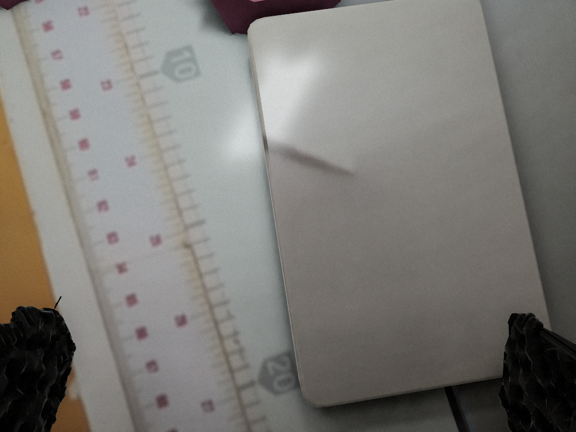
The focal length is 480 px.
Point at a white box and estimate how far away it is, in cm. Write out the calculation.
Pixel: (375, 201)
Edges: (371, 3), (430, 389)
Size in pixels = √((430 - 371)² + (389 - 3)²) = 390 px
Physical size ≈ 11.0 cm
Distance from the camera = focal length · physical size / size in pixels = 480 · 11.0 / 390 = 13.5 cm
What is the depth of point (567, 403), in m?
0.08
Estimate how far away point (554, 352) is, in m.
0.08
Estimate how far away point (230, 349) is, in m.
0.14
